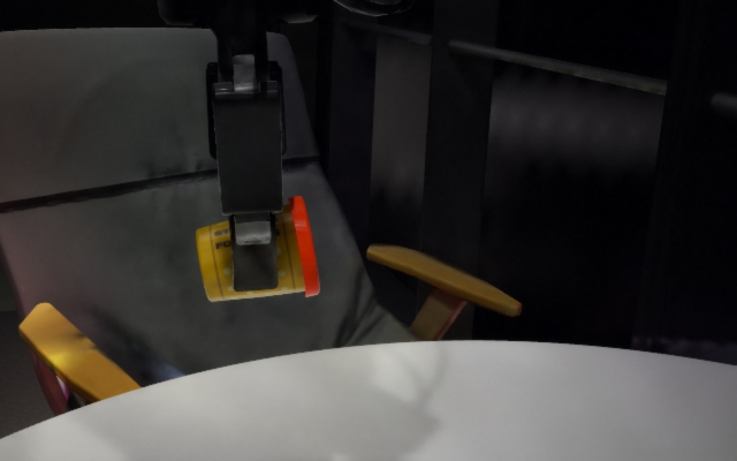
the surface at (x=84, y=82) or the surface at (x=465, y=243) farther away = The surface at (x=465, y=243).
sensor-to-surface at (x=486, y=293) distance = 1.48 m.
the surface at (x=131, y=314) distance from lens = 1.43 m.
the surface at (x=152, y=76) z-depth = 1.51 m.
